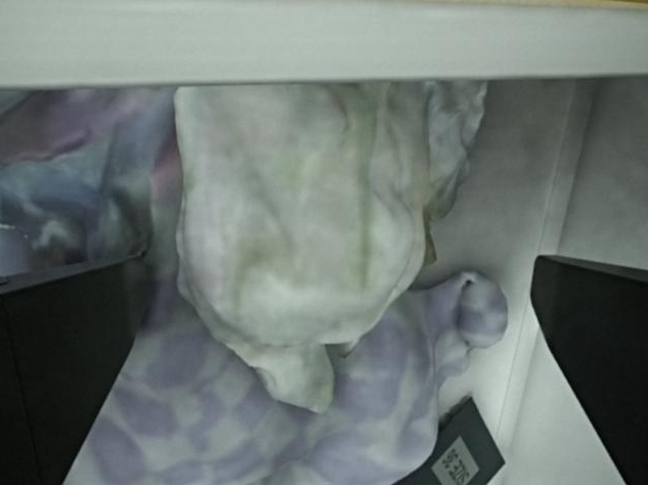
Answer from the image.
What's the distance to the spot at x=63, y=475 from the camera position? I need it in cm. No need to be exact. around 11 cm
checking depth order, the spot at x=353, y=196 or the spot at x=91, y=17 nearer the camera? the spot at x=91, y=17
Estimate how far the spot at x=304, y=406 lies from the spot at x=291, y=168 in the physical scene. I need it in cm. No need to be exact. around 11 cm
